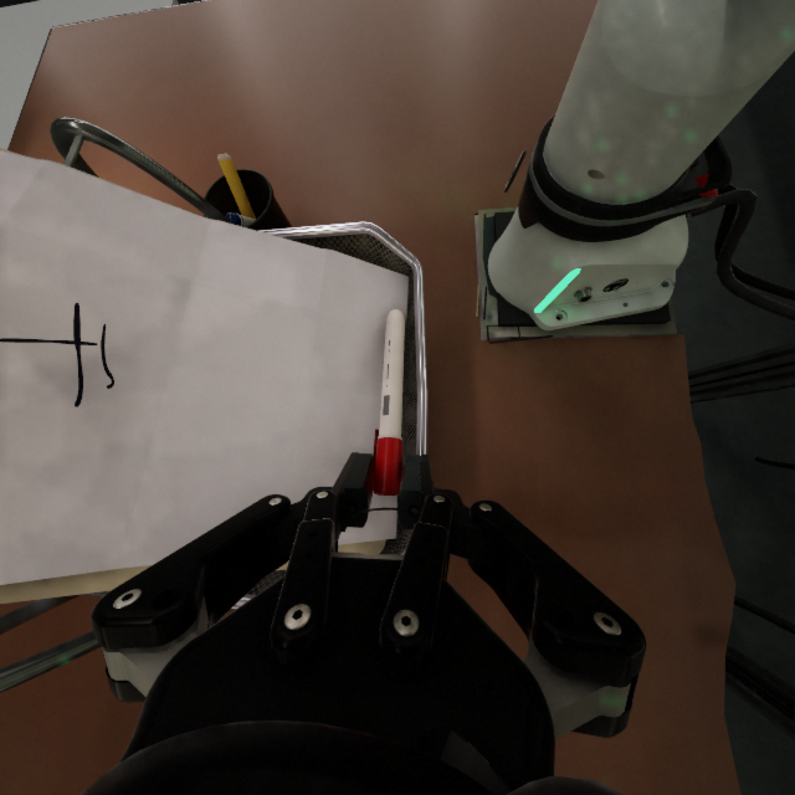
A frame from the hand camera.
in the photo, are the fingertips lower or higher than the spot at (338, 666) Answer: The fingertips are higher in the photo.
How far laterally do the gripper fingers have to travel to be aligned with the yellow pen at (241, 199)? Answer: 20.4 centimetres left, roughly.
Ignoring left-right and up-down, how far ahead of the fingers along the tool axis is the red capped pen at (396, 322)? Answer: Roughly 5.0 centimetres.
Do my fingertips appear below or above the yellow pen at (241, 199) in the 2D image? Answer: In the 2D image, the fingertips are below the yellow pen at (241, 199).
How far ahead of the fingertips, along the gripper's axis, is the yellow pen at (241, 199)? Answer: Looks like 21.3 centimetres.
